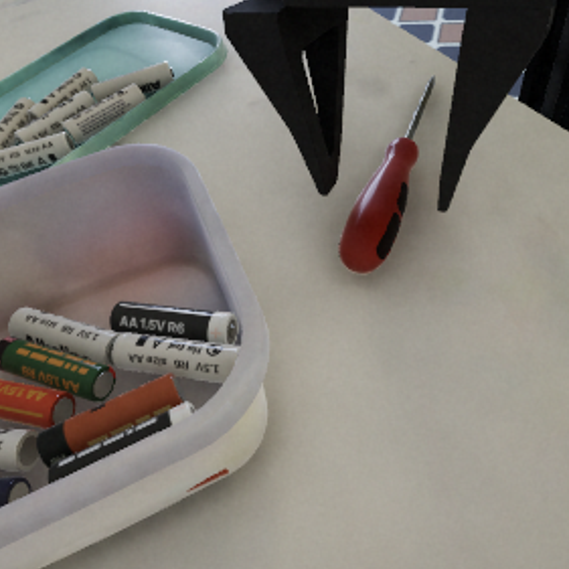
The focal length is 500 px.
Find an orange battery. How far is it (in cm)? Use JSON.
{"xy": [31, 410], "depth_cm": 17.4}
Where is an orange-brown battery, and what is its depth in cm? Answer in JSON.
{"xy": [77, 426], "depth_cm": 16.7}
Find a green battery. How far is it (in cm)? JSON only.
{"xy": [73, 377], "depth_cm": 17.9}
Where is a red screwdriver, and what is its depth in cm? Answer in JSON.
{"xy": [387, 189], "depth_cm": 20.4}
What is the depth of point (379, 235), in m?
0.191
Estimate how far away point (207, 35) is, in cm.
33.9
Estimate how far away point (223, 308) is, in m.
0.206
